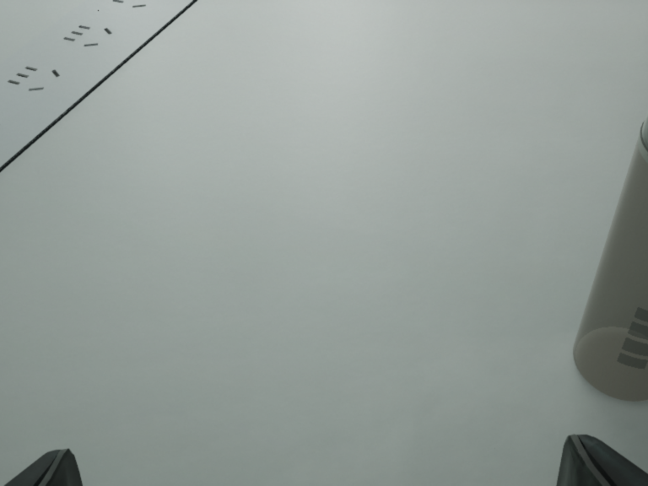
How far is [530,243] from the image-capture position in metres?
0.260

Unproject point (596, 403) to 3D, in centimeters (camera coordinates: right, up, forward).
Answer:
(7.9, -4.7, 21.4)

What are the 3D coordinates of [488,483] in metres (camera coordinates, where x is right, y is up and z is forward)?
(0.045, -0.065, 0.199)

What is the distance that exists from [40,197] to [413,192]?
149 millimetres

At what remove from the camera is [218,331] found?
24.0 centimetres

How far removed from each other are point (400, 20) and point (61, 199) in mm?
192

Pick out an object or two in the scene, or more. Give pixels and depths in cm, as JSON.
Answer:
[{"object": "pump bottle", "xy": [643, 328], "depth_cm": 18.9}]

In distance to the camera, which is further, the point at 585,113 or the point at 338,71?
the point at 338,71

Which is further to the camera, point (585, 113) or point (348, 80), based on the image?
point (348, 80)

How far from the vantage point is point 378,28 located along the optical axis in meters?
0.370

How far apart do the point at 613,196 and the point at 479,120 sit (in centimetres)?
6.6

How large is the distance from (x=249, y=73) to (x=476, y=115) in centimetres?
10.9

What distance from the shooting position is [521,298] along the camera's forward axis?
0.798ft

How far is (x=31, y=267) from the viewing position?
0.871ft

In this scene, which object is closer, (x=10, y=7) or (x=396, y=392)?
(x=396, y=392)

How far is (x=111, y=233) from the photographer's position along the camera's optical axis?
0.276 meters

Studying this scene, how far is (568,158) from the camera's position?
29.1 cm

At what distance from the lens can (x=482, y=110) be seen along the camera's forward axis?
317mm
